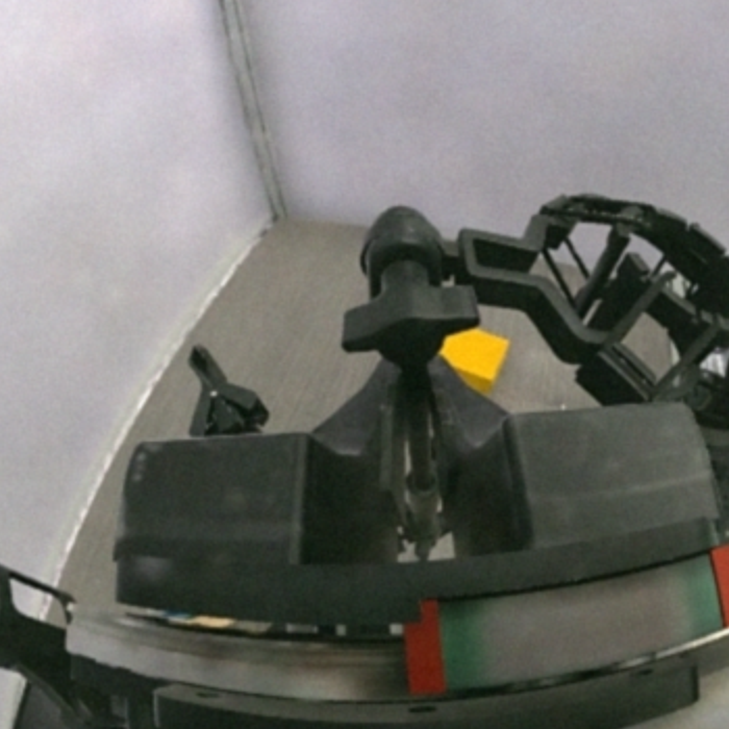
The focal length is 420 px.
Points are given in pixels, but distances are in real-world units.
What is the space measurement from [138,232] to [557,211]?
1.889 feet

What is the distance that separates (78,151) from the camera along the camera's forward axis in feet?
1.260

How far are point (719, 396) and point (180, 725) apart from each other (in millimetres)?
499

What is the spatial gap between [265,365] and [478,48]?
521 mm

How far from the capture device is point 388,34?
0.469m

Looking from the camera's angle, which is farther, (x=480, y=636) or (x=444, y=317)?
(x=444, y=317)

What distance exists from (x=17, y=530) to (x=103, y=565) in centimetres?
13.0

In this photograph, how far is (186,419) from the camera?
0.527 metres

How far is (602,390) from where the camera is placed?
8.4cm

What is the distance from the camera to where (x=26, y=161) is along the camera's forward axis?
0.324 metres

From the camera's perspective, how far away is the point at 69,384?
18.17 inches

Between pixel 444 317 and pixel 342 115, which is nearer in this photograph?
pixel 444 317

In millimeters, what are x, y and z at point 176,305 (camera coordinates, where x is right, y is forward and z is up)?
(-305, 633, 98)

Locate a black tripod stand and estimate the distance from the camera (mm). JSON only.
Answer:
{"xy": [392, 328], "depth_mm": 80}

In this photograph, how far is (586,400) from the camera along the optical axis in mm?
463

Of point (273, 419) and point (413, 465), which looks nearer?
point (413, 465)

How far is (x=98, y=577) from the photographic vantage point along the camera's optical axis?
0.409 meters

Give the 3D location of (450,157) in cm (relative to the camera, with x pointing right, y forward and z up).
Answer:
(12.7, 60.1, 32.9)
